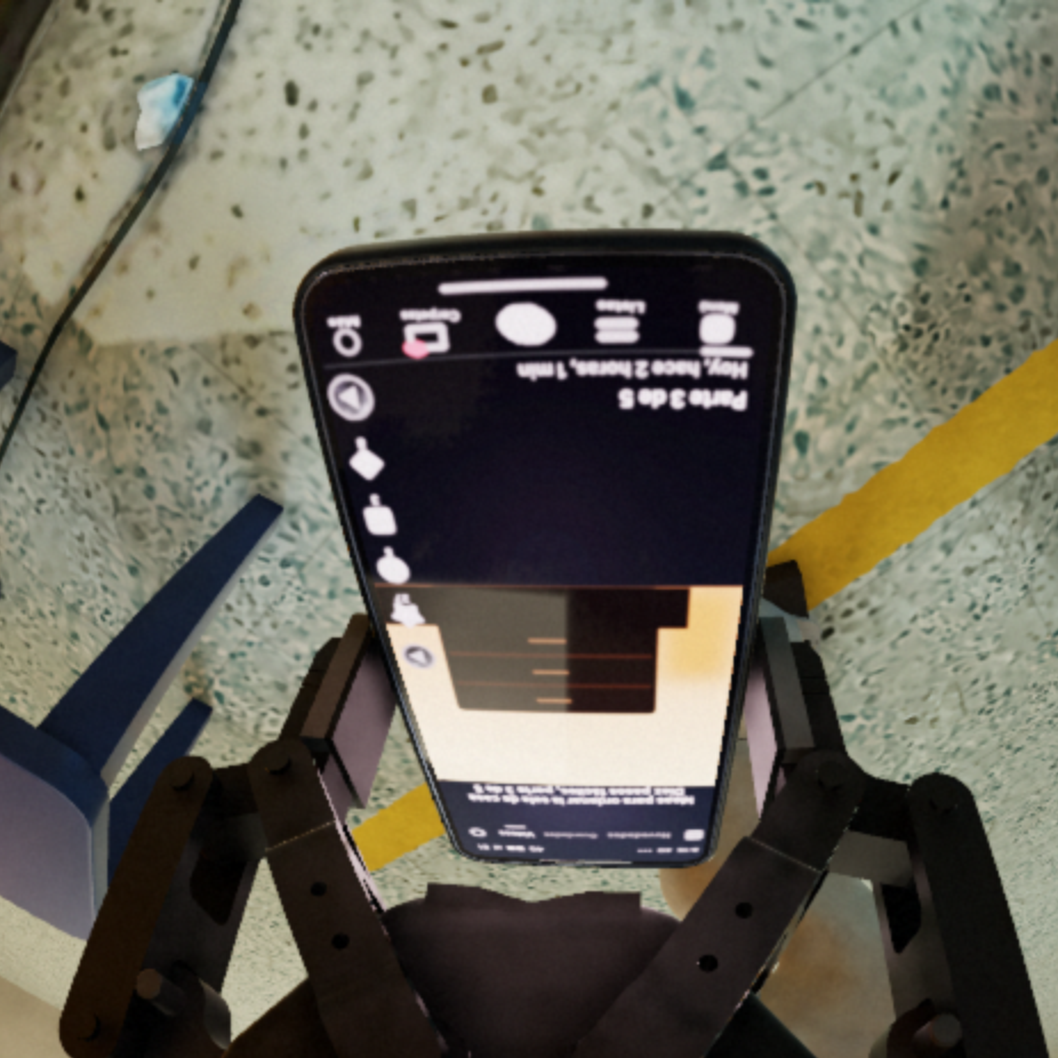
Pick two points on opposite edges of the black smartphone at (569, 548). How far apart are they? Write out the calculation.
Real span ≈ 7.6 cm
Opposite edges: (347, 548), (767, 548)
Apparent span = 767 − 347 = 420 px
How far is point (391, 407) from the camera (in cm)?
10.3
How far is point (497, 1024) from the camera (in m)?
0.072
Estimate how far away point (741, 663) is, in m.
0.136
